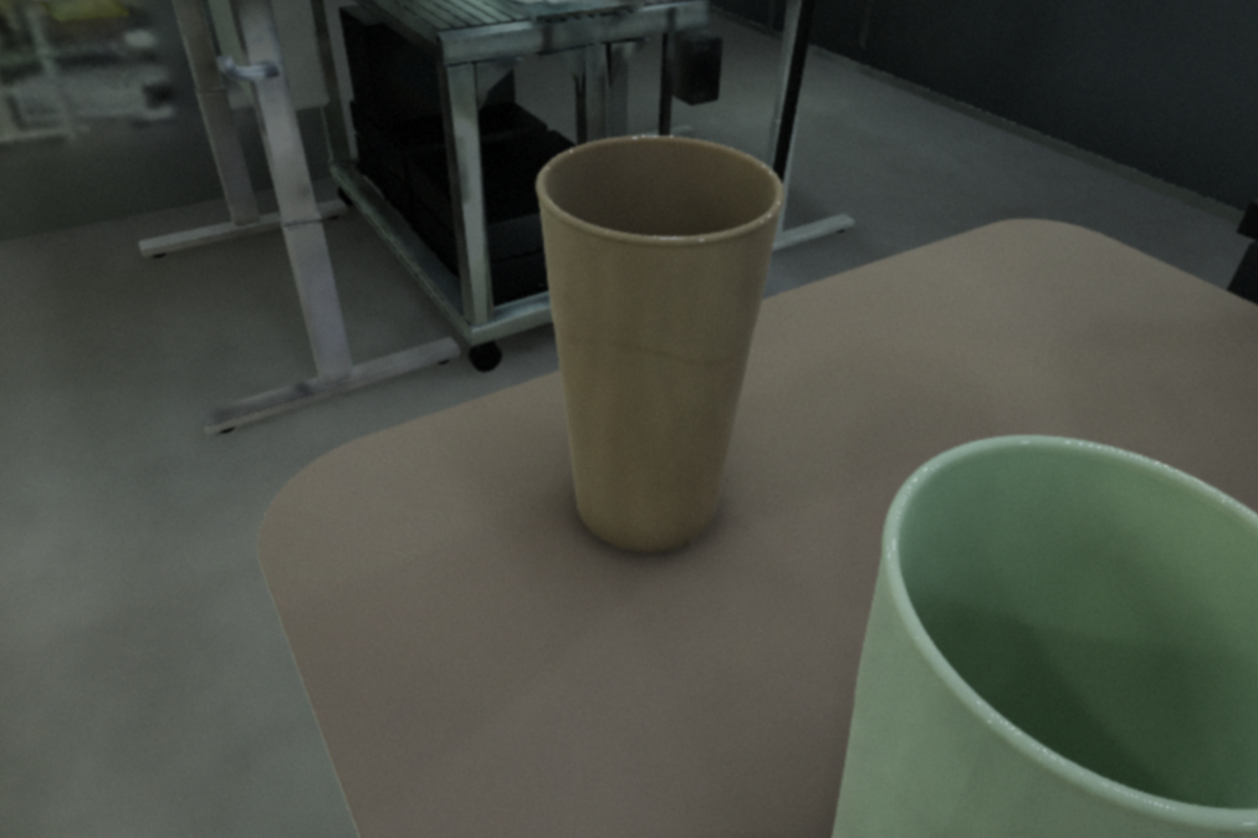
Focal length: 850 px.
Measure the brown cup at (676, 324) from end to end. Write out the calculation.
Physical size: about 16.8 cm
Edges: (653, 135), (703, 531)
Size in pixels = sqrt((703 - 653)^2 + (531 - 135)^2) = 399 px
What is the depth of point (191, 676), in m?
1.324
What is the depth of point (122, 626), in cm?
139.2
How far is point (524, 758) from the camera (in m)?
0.293
